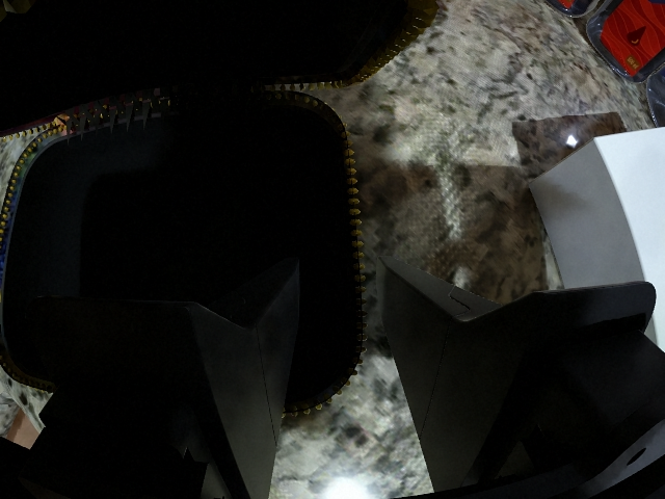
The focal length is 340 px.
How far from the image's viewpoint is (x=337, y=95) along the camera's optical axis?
13.7cm

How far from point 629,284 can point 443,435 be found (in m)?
0.05

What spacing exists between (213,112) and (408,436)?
135 millimetres

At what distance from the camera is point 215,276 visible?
116mm

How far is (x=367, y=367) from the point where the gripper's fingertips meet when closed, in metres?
0.04

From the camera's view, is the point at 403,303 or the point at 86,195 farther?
the point at 86,195

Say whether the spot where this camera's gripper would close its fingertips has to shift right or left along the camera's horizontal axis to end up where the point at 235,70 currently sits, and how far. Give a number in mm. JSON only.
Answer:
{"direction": "left", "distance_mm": 33}

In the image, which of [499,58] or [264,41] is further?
[499,58]

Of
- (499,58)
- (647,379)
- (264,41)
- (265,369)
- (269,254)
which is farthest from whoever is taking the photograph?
(499,58)

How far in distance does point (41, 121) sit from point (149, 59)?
0.05 metres

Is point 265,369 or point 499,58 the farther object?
point 499,58

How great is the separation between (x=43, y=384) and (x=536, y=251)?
0.20 meters

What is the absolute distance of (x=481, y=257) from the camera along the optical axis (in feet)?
0.41

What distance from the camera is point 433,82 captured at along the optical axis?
141 millimetres

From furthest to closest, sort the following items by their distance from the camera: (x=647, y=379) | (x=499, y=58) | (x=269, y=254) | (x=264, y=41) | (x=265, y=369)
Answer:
1. (x=499, y=58)
2. (x=269, y=254)
3. (x=264, y=41)
4. (x=265, y=369)
5. (x=647, y=379)

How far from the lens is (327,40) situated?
0.08 m

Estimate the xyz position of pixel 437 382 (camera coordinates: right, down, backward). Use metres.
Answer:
(0.021, 0.027, -0.063)

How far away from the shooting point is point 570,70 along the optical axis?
153 mm

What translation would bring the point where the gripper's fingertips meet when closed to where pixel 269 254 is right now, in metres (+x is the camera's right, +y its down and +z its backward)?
(-0.024, -0.006, -0.009)

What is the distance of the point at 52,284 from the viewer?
0.11m

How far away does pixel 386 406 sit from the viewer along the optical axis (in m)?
0.11

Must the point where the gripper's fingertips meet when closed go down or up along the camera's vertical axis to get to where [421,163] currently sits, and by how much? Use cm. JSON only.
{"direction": "up", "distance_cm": 4.3}

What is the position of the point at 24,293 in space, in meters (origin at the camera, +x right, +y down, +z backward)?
(-0.128, 0.018, -0.098)

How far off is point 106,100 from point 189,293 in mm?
79

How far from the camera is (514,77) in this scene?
14.6cm

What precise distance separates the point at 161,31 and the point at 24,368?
0.420 ft

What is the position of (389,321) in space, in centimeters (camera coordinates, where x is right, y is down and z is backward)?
(1.6, 2.0, -9.3)
